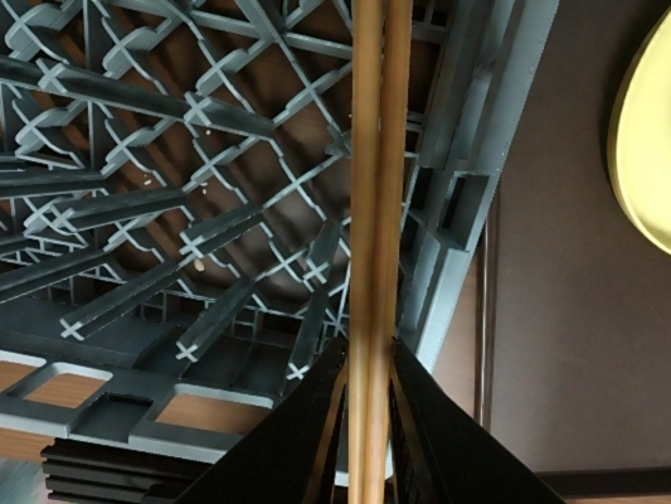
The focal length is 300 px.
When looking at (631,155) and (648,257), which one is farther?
(648,257)

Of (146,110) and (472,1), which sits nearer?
(472,1)

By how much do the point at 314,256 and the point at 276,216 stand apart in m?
0.099

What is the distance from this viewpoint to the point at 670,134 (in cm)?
17.3

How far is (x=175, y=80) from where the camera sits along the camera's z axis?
0.201 meters

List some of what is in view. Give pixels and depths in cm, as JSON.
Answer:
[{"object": "grey dishwasher rack", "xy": [121, 345], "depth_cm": 20.5}, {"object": "wooden chopstick", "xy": [385, 209], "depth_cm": 8.4}]

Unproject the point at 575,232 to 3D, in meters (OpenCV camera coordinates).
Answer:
(0.170, -0.014, 0.199)

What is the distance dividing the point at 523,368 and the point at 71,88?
1.040 ft

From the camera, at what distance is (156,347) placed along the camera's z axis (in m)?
0.219

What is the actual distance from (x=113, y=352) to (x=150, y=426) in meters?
0.065

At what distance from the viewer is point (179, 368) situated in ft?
0.690

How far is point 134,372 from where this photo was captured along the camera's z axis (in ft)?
0.633

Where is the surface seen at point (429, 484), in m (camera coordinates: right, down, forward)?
(0.014, 0.034, 0.042)

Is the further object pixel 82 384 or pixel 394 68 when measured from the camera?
pixel 82 384

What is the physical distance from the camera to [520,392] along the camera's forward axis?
241 millimetres

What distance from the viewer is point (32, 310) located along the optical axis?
223mm

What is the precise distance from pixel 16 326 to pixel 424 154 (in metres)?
0.276

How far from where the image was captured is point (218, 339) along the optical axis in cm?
24.7
